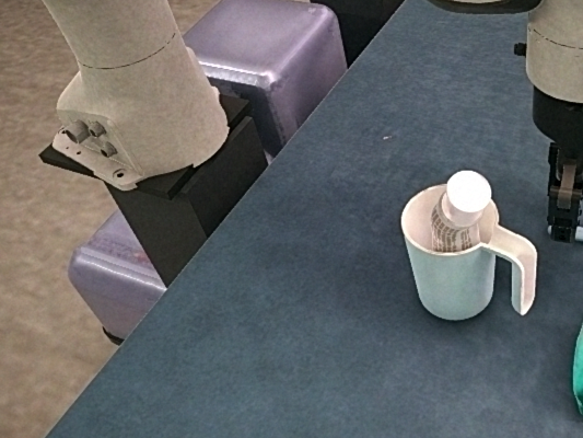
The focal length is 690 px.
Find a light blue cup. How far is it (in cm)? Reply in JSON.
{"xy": [471, 285], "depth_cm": 57.8}
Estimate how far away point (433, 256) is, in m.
0.55
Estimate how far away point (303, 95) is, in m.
0.99
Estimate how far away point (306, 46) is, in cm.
97.9
